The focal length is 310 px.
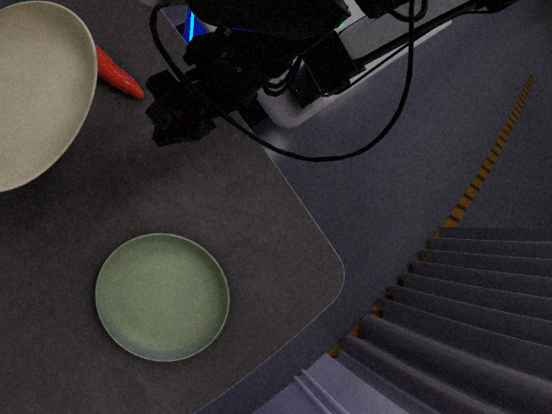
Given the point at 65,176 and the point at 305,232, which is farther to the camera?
the point at 305,232

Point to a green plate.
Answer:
(134, 294)

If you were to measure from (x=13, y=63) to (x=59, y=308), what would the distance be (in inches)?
13.80

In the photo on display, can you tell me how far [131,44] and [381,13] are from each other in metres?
0.41

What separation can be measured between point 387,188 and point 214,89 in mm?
1422

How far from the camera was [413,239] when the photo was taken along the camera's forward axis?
1.56m

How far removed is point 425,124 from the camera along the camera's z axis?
162.6cm

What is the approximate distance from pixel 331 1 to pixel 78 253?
442mm

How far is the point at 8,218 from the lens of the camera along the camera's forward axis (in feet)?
1.12

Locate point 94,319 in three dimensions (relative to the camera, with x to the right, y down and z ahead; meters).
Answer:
(-0.271, 0.176, 0.386)

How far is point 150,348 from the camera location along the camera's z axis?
15.92 inches

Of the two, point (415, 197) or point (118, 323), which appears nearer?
point (118, 323)

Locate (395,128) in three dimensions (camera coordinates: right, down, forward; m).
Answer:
(0.652, -0.414, 1.537)

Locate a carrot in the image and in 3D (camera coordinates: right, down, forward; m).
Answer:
[111, 68], at (-0.243, -0.205, 0.376)

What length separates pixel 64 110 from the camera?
22.7 cm

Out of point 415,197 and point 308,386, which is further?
point 415,197

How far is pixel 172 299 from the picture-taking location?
0.43m

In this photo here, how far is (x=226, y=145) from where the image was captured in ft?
1.52

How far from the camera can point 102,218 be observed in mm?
397
